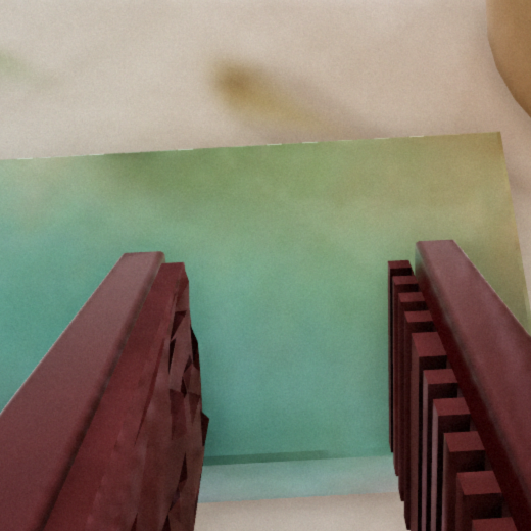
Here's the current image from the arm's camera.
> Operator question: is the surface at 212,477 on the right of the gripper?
no
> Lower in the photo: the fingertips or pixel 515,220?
the fingertips
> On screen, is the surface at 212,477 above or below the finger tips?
below
